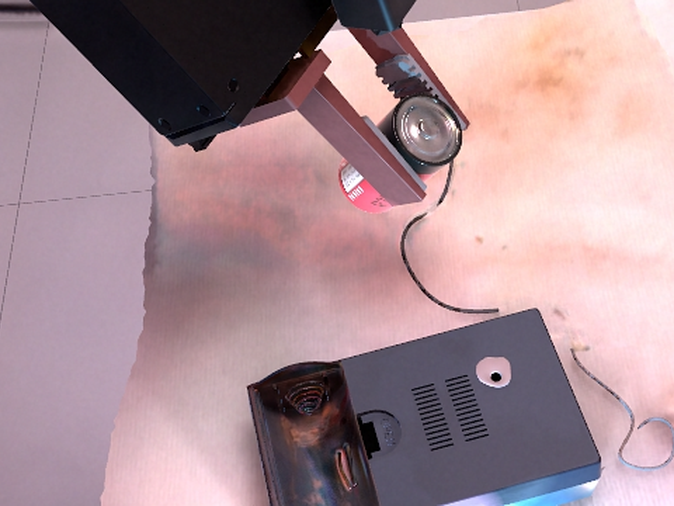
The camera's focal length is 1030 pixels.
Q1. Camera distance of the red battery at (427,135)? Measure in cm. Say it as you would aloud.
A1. forty-one centimetres

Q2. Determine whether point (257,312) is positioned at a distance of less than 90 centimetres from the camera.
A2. yes

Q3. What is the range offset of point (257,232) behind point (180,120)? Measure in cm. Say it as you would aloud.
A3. fifteen centimetres

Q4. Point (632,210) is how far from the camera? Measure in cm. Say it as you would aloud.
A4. forty-nine centimetres

